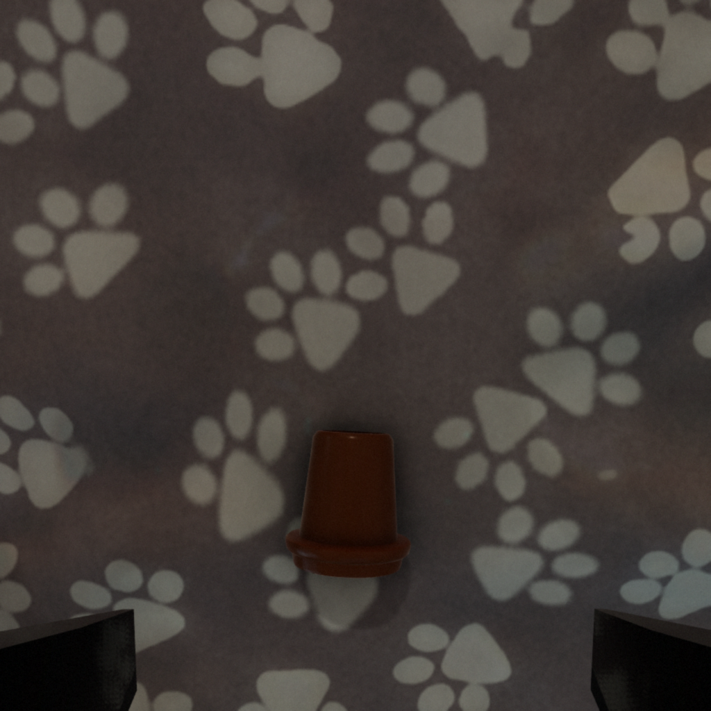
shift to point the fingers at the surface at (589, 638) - Right 6 centimeters, down 5 centimeters.
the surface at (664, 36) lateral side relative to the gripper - Right.
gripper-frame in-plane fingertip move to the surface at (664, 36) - Right 7 centimeters, up 10 centimeters.
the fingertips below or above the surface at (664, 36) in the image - Below.
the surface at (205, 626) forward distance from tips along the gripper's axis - 10 centimeters.
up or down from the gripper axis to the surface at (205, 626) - Down.
